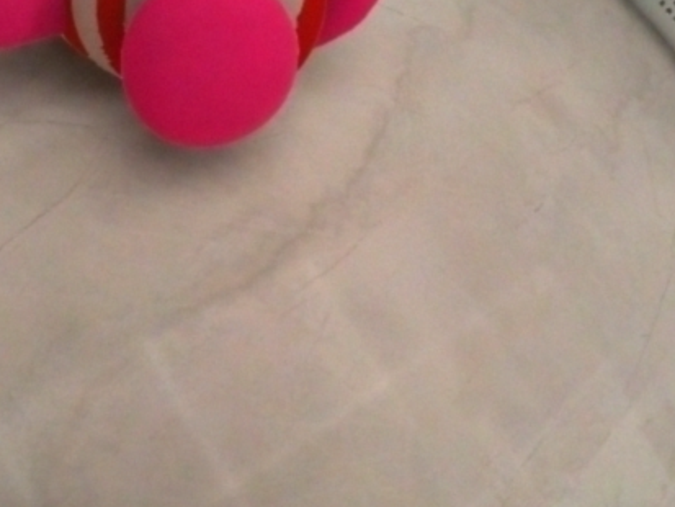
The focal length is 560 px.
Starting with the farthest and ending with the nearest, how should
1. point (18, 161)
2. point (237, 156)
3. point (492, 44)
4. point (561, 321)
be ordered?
point (492, 44)
point (561, 321)
point (237, 156)
point (18, 161)

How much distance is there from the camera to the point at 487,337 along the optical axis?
0.604ft

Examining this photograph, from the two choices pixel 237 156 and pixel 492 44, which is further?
pixel 492 44

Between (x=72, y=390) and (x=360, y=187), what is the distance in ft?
0.37

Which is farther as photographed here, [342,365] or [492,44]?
[492,44]

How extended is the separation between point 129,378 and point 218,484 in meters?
0.03

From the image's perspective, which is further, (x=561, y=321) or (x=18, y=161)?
(x=561, y=321)

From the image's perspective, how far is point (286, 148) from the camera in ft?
0.60

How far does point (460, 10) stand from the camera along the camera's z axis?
0.28 metres

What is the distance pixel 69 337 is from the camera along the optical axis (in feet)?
0.41

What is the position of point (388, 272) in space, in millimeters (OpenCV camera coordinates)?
(16, 6, 178)

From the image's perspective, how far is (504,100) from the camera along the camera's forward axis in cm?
25.9

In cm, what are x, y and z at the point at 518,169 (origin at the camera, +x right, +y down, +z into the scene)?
(7.9, -3.8, 23.7)

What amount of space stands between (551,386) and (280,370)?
0.334 ft

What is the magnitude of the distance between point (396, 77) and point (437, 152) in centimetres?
3.9

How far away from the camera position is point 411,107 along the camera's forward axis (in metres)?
0.22

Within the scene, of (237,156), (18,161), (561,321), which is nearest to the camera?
(18,161)

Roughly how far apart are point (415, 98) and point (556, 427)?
0.14 meters

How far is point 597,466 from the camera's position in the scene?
180 mm

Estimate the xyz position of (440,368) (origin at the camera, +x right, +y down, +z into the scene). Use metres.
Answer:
(0.032, 0.035, 0.170)

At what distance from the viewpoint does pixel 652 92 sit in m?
0.38

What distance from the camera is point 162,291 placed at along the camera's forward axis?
0.14 m

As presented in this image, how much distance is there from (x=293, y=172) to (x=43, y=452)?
0.368ft
